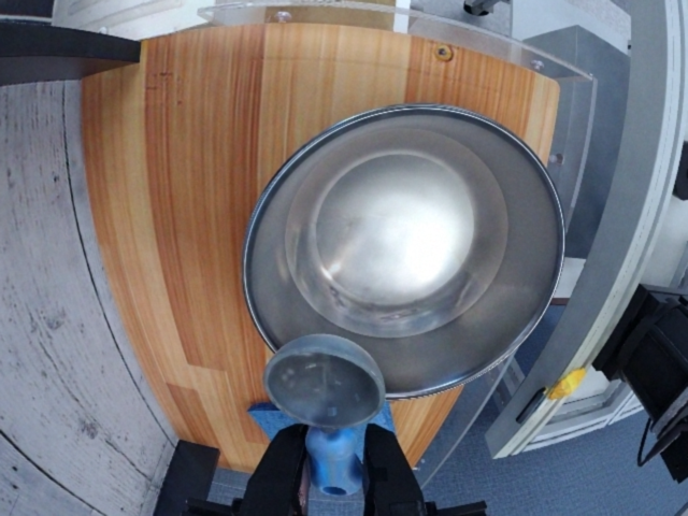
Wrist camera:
> closer to camera: point [202, 381] or the grey scoop near [320, 383]?
Between point [202, 381] and the grey scoop near [320, 383], the one that comes first in depth is the grey scoop near [320, 383].
> Work out how far the silver metal bowl near [415, 281] is from the camera's viewpoint.
Looking through the camera, the silver metal bowl near [415, 281] is about 152 millimeters away.
> Say how far point [202, 381] is from point [337, 180].
A straight line from point [202, 381] to point [337, 180] would be 175 millimeters long.
